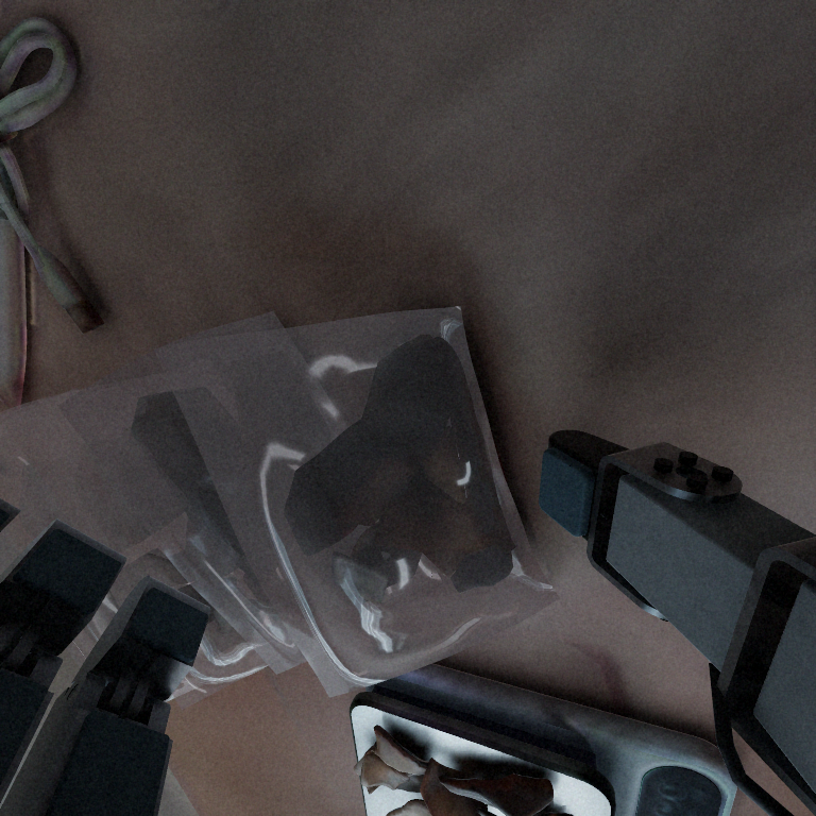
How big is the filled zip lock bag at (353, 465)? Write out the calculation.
Real size ≈ 14.4 cm
Opposite edges: (306, 325), (422, 667)
Size in the image = sqrt((422 - 306)^2 + (667 - 325)^2) = 361 px
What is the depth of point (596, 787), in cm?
17.2
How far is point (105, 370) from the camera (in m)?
0.239
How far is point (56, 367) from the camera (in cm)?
25.4
